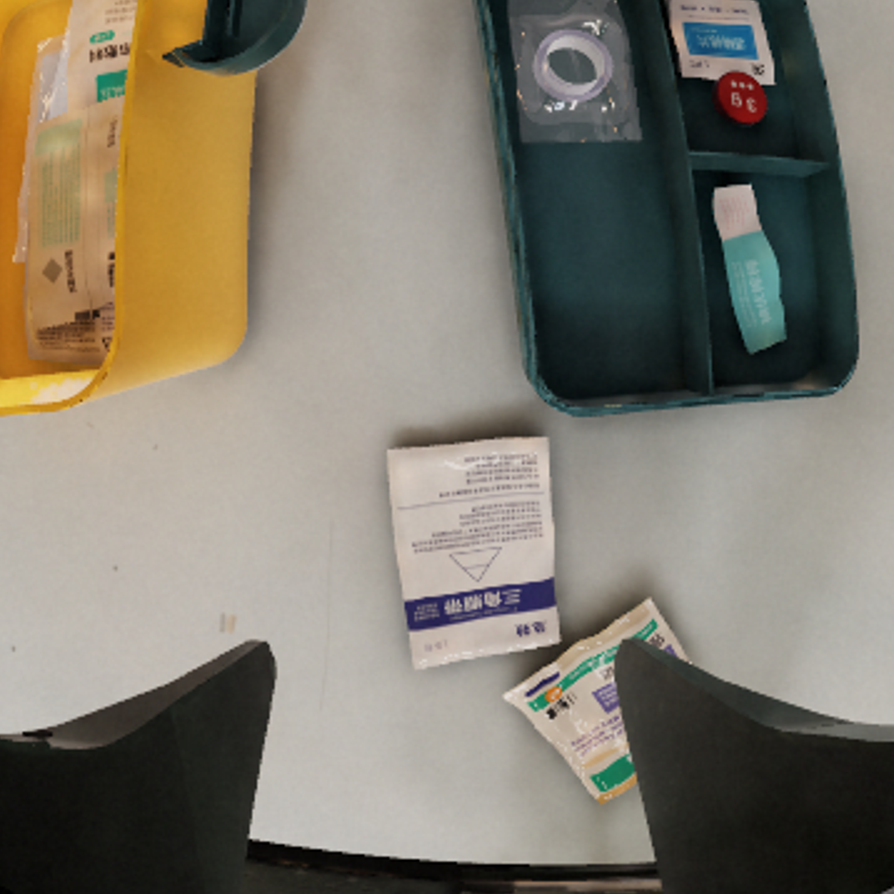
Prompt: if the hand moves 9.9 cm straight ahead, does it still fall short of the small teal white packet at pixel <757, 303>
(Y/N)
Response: Y

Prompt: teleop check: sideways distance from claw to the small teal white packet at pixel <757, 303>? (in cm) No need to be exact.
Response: 14 cm to the right

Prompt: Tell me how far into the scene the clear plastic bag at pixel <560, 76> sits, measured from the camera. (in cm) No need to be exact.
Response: 20 cm

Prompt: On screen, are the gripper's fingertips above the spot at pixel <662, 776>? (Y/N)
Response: Y

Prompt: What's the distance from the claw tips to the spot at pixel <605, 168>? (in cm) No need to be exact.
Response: 21 cm

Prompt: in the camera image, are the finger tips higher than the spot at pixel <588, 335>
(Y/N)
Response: N

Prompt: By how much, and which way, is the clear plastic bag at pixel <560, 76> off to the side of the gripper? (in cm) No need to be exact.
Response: 5 cm to the right

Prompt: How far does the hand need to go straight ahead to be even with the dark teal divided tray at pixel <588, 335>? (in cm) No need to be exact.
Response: 16 cm

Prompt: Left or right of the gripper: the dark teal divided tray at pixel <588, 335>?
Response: Right

